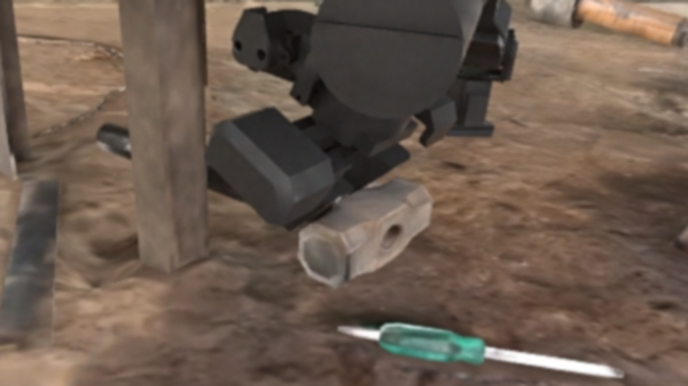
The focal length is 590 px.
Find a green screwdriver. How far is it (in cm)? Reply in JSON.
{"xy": [468, 348], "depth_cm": 34.4}
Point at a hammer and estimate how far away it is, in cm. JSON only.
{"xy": [346, 238], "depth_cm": 33.4}
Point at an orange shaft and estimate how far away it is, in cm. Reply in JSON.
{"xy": [608, 16], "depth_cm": 151.5}
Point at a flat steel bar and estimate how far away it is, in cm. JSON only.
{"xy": [34, 242], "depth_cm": 44.6}
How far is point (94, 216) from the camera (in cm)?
52.2
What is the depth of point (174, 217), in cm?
40.1
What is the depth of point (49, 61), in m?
0.948
